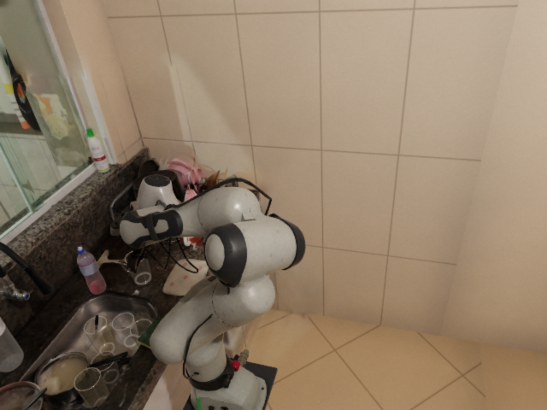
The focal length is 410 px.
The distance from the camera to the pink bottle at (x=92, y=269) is 1.55 m.
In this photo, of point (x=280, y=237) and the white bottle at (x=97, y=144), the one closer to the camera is point (x=280, y=237).
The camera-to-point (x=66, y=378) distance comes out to 1.39 m.
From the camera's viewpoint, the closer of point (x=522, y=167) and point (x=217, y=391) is point (x=217, y=391).
